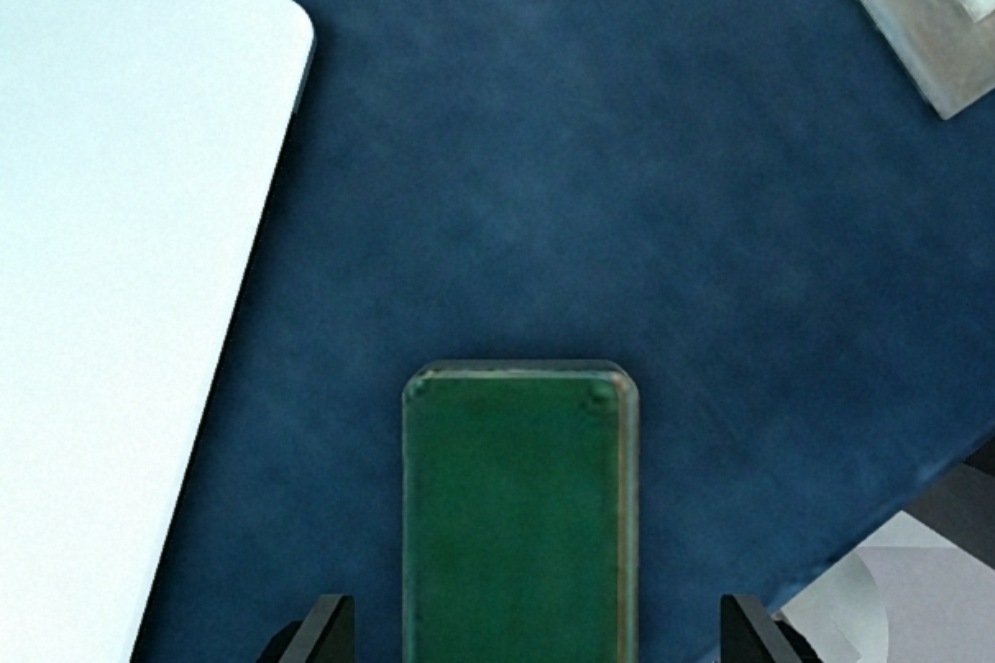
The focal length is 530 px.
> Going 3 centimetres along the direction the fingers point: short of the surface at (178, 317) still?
yes
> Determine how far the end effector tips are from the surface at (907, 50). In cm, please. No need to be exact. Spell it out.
twenty-one centimetres
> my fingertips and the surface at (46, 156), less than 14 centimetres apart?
no
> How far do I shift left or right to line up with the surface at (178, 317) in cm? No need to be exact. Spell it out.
left by eleven centimetres
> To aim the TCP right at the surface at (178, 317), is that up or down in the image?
up
